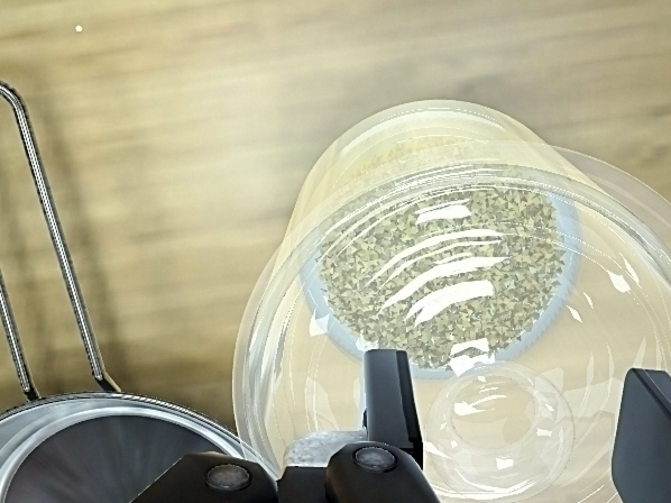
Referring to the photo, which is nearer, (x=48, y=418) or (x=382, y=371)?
(x=382, y=371)

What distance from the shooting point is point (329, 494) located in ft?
0.398

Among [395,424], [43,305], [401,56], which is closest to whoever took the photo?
[395,424]

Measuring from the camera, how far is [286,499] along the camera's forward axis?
0.404 feet

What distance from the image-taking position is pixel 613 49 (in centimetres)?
25.4

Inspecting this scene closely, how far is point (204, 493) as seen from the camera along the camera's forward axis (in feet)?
0.371

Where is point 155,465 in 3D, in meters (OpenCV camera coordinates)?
(-0.054, 0.065, 0.293)

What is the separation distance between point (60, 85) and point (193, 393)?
0.316ft

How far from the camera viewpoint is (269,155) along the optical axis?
0.265 m

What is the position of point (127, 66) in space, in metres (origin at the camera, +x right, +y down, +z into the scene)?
(-0.056, -0.050, 0.258)

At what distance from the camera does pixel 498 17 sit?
25.2 cm

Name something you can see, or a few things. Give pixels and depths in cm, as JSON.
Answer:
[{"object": "silver pan", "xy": [43, 483], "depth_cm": 29.5}]

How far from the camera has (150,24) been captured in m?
0.255

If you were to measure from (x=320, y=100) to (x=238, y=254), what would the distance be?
0.163 feet

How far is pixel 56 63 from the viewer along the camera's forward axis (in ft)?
0.847

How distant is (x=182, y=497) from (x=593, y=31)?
0.611 feet

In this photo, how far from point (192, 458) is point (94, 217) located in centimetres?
16.3

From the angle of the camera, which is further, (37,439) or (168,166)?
(37,439)
